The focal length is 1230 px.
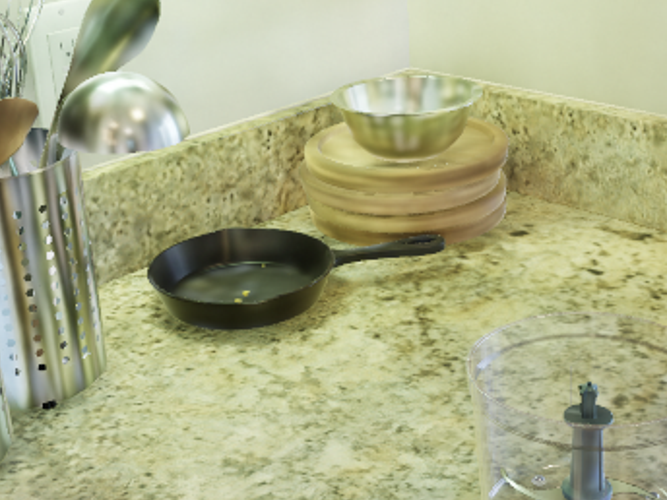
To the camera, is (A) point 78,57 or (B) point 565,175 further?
(B) point 565,175

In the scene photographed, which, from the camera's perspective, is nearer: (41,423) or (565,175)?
(41,423)

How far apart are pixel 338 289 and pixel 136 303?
17.3 centimetres

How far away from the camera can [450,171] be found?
1.09 meters

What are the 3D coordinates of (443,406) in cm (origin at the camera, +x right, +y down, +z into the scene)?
(7.6, 10.9, 86.6)

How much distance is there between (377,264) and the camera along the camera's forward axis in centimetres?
110.0

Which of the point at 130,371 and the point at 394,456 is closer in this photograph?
the point at 394,456

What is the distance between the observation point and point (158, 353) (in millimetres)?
962

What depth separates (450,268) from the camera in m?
1.08

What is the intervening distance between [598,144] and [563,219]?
0.08 meters

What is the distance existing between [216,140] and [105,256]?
0.15 m

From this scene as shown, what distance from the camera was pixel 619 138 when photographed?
1135mm

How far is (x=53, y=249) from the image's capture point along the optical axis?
2.799 feet

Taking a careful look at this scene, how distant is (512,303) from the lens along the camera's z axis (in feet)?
3.32

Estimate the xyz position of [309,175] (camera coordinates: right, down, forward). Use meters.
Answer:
(-0.023, -0.070, 1.152)

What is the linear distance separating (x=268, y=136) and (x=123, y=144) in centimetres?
42.6

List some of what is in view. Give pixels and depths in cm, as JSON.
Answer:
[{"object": "ladle", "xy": [132, 117], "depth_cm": 77.1}]

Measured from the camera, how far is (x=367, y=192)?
1.10m
